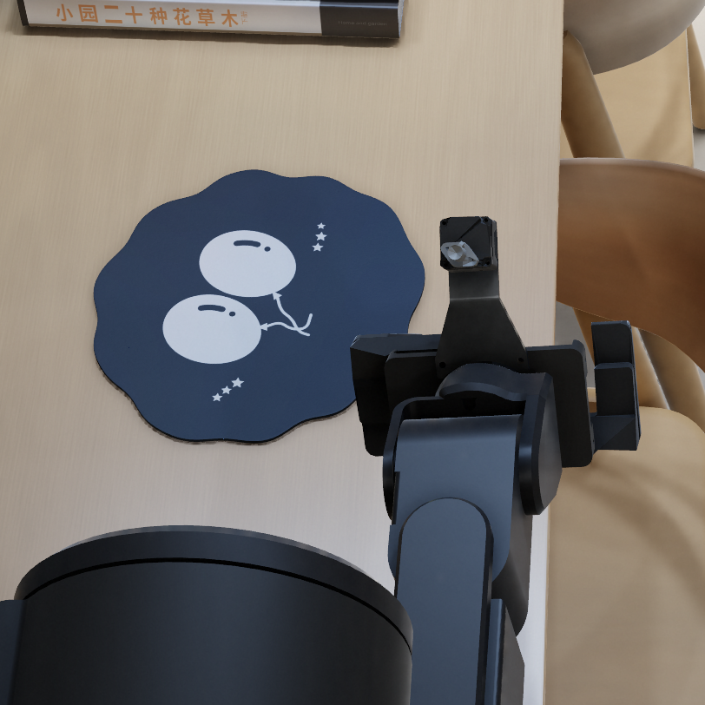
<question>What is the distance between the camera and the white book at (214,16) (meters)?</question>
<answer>Roughly 1.72 metres</answer>
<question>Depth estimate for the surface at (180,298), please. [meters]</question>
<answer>Roughly 1.59 metres</answer>
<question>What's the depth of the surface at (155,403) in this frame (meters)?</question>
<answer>Roughly 1.54 metres</answer>
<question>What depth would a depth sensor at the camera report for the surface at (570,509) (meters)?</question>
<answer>Roughly 1.84 metres</answer>
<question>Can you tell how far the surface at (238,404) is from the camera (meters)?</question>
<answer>Roughly 1.54 metres</answer>
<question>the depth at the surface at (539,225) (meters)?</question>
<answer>Roughly 1.61 metres</answer>
